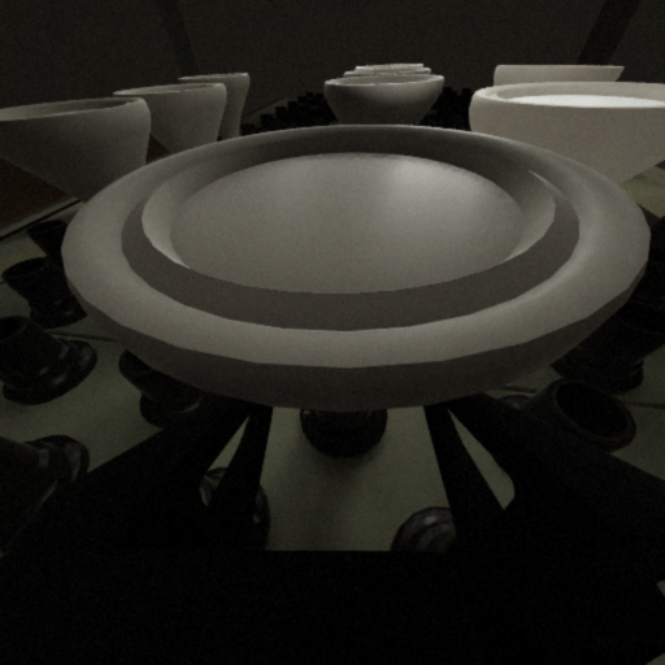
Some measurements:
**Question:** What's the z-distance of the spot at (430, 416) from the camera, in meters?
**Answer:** Roughly 0.103 meters from the viewpoint.

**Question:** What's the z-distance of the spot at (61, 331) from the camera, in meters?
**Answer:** Roughly 0.242 meters from the viewpoint.

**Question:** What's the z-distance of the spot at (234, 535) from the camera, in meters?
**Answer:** Roughly 0.081 meters from the viewpoint.

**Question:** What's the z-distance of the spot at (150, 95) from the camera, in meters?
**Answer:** Roughly 0.252 meters from the viewpoint.

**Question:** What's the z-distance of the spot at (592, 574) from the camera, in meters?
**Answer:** Roughly 0.046 meters from the viewpoint.

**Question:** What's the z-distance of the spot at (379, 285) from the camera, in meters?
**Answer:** Roughly 0.043 meters from the viewpoint.

